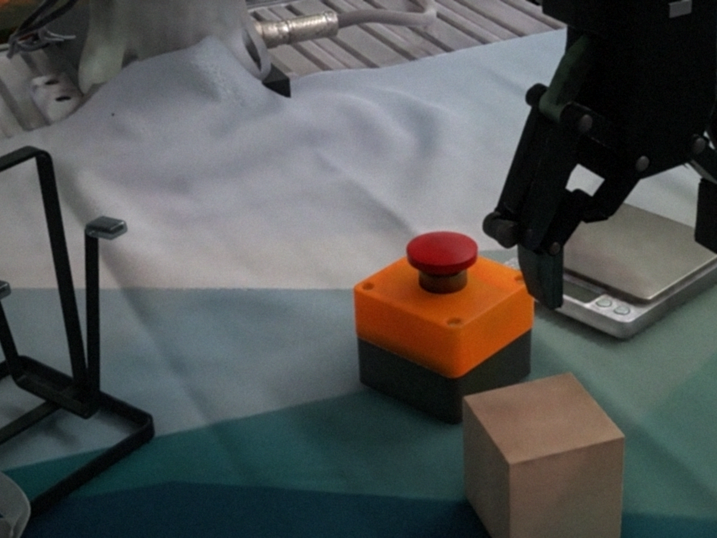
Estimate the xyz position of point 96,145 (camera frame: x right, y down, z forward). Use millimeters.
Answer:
(-209, -98, 1084)

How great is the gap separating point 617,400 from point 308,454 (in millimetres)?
178

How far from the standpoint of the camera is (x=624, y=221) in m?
0.922

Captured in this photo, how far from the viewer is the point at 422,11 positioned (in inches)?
55.20

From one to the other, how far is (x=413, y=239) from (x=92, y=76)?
0.457 m

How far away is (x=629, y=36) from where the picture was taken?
1.957ft

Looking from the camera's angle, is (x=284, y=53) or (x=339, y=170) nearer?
(x=339, y=170)

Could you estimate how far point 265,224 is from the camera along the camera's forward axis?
98.8 cm

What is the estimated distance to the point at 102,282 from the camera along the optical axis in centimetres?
92.2

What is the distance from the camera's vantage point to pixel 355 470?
2.384ft

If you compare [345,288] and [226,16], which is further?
[226,16]

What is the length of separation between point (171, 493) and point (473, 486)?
0.160 meters

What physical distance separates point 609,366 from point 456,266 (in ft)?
0.417

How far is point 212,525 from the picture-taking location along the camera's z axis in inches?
27.23

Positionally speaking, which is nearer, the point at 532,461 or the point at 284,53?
the point at 532,461

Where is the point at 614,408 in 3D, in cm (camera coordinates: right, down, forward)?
(14.3, 7.9, 76.5)

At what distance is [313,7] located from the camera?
142.9 centimetres
